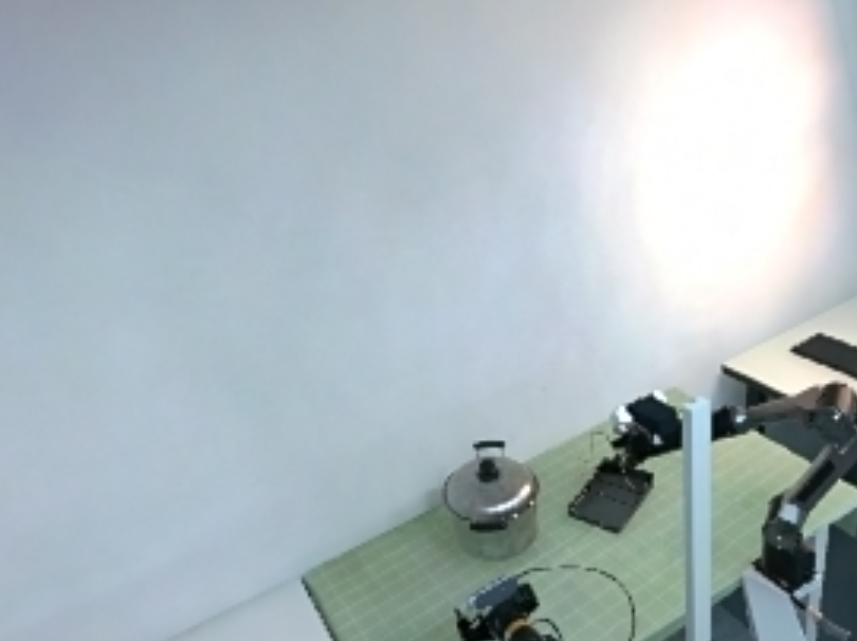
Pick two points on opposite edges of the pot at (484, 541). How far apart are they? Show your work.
Actual span ≈ 19.7 cm
Edges: (453, 539), (539, 526)
Apparent span = √((539 − 453)² + (539 − 526)²) = 87 px
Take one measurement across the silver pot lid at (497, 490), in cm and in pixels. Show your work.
Actual span ≈ 20.7 cm
Edges: (444, 490), (536, 490)
Apparent span = 536 − 444 = 92 px
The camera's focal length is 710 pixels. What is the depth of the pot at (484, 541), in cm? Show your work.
Distance from the camera = focal length × actual span ÷ apparent span = 710 × 19.7 ÷ 87 = 160.8 cm
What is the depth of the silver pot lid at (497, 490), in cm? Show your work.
Distance from the camera = focal length × actual span ÷ apparent span = 710 × 20.7 ÷ 92 = 159.8 cm
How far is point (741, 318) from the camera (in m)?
2.17
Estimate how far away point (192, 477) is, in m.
1.44
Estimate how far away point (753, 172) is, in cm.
198.1
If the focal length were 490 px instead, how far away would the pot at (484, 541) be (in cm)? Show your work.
Distance from the camera = focal length × actual span ÷ apparent span = 490 × 19.7 ÷ 87 = 111.0 cm
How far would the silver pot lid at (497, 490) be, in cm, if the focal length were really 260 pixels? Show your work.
Distance from the camera = focal length × actual span ÷ apparent span = 260 × 20.7 ÷ 92 = 58.5 cm
